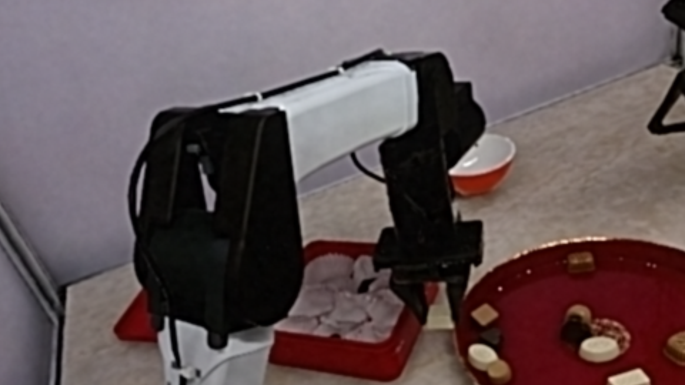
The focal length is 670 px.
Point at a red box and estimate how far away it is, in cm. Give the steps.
Location: (354, 364)
Opposite edges: (282, 365), (416, 340)
Apparent size = sqrt((416 - 282)^2 + (365 - 340)^2) = 136 px
Physical size: about 16.7 cm
Depth = focal length * physical size / apparent size = 670 * 16.7 / 136 = 82.3 cm
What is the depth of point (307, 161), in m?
0.435
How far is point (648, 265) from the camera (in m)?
0.794
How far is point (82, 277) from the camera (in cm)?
119.1
